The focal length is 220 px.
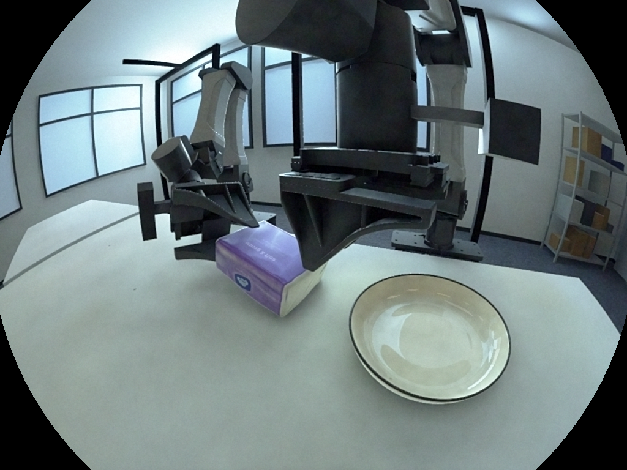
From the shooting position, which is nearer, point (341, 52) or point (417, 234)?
point (341, 52)

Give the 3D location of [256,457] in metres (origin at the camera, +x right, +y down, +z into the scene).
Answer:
(-0.043, 0.167, 0.103)

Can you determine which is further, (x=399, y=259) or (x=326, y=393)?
(x=399, y=259)

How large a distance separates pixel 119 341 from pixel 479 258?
601mm

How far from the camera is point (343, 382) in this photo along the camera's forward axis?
172 millimetres

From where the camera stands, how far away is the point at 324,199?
149 mm

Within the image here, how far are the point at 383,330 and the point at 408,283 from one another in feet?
0.271

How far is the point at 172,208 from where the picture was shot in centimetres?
26.1

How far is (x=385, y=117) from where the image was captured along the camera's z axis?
112 millimetres

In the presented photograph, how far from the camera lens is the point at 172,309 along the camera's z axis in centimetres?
25.5

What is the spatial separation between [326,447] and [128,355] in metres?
0.234

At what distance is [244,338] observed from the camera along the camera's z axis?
22.2 centimetres

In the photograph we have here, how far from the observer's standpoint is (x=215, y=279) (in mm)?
326

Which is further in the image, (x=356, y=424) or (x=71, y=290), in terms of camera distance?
(x=71, y=290)

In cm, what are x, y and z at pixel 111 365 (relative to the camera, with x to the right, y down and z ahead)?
(-23.3, 15.1, 14.9)

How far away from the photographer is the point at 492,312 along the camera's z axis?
192mm

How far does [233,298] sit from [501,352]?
333mm
